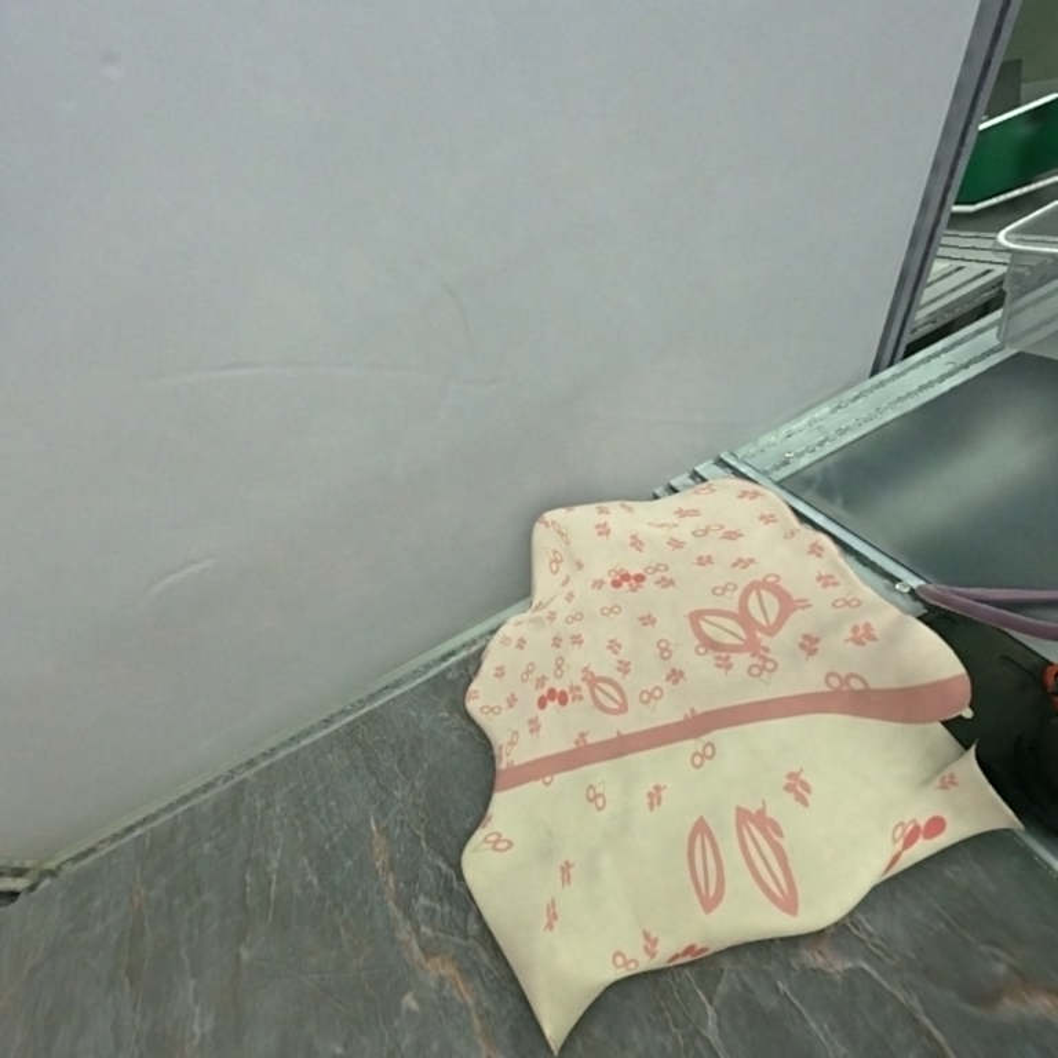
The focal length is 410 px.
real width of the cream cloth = 28.9 cm.
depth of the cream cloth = 24.4 cm.
